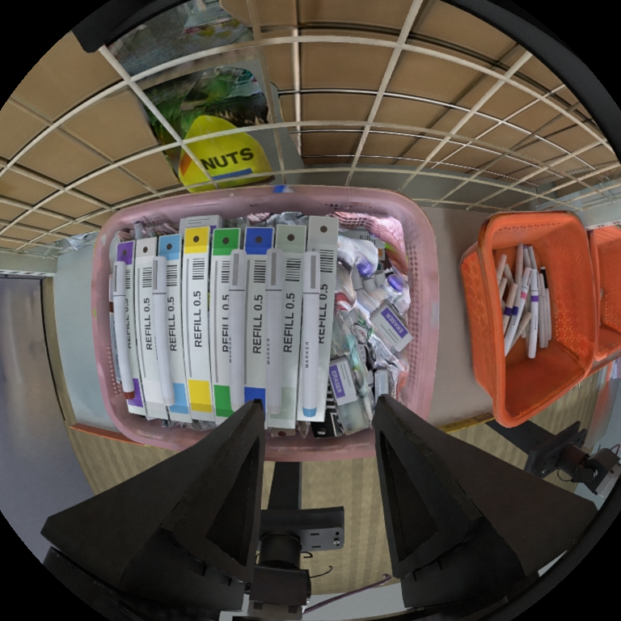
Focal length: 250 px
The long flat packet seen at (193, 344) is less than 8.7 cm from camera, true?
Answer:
No.
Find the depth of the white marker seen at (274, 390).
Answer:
20.5 cm.
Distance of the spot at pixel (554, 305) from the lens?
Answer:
29.2 cm.
